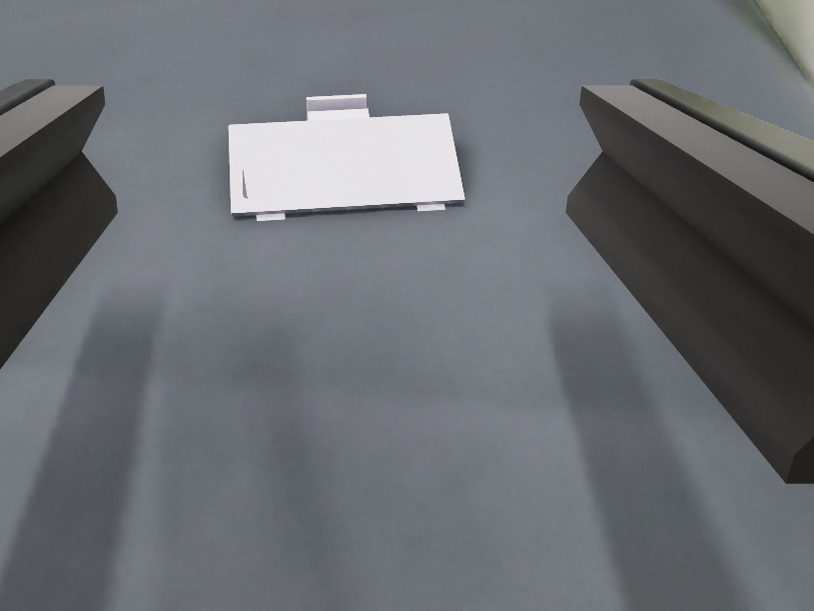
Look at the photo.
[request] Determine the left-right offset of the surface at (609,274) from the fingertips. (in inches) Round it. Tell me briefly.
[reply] Should be 2 inches to the right.
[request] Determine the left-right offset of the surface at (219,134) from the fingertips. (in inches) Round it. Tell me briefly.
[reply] Should be 1 inch to the left.
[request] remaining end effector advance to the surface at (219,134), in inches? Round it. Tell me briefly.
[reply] 2 inches more.
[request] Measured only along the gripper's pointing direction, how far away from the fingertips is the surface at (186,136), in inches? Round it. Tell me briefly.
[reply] Estimated 2 inches.
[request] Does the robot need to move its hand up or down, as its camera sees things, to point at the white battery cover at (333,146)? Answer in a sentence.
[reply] It's down.
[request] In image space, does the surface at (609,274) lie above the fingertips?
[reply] No.
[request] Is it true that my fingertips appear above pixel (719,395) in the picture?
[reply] Yes.
